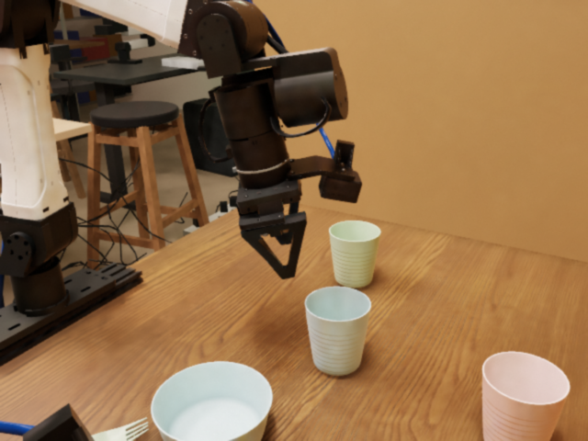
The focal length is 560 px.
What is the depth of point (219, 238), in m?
1.015
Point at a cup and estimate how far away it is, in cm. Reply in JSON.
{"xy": [334, 338], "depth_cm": 62.2}
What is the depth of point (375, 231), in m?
0.846
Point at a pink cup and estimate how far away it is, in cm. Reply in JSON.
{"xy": [509, 407], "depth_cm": 49.9}
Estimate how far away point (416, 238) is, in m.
1.001
